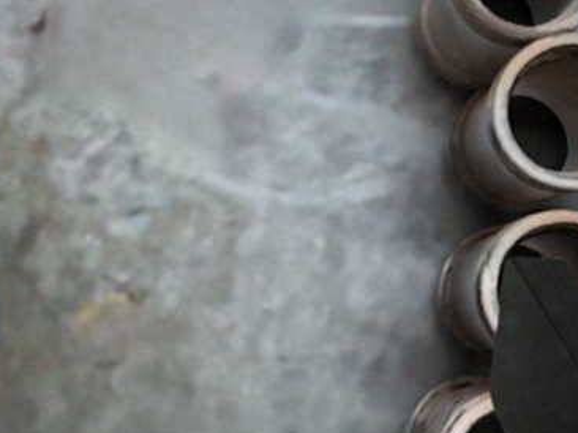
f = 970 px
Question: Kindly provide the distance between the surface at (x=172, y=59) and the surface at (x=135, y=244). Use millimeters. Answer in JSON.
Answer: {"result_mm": 85}

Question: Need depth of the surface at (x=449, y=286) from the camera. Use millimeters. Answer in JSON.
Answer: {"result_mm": 416}

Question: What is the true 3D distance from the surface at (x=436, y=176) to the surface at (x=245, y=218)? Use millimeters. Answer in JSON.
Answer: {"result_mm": 87}

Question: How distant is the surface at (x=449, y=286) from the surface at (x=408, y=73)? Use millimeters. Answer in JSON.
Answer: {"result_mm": 98}

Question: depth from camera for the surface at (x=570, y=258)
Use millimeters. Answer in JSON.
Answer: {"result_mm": 393}

